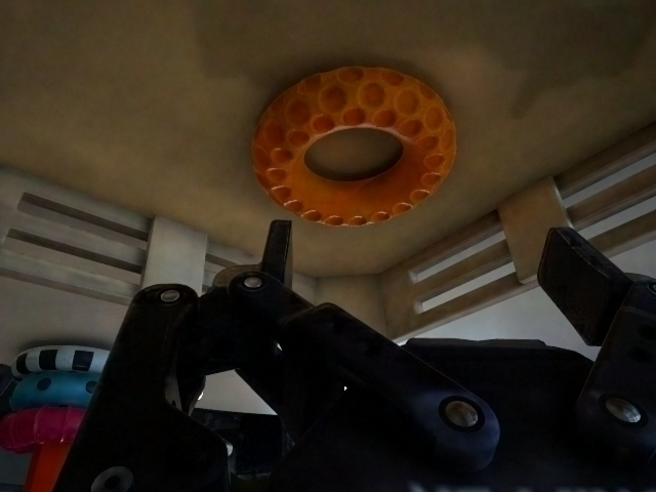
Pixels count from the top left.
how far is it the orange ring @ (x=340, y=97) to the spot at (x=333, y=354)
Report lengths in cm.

around 11.2 centimetres

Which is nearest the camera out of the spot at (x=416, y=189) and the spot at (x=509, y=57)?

the spot at (x=509, y=57)

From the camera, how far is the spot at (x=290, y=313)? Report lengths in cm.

around 10.0 centimetres

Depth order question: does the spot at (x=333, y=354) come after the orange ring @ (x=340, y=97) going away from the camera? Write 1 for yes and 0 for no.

0

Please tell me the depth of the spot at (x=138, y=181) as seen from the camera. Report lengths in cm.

around 22.9 centimetres

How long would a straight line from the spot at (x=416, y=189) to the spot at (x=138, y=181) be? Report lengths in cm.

around 13.5 centimetres

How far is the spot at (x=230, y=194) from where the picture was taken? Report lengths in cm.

around 24.1 centimetres

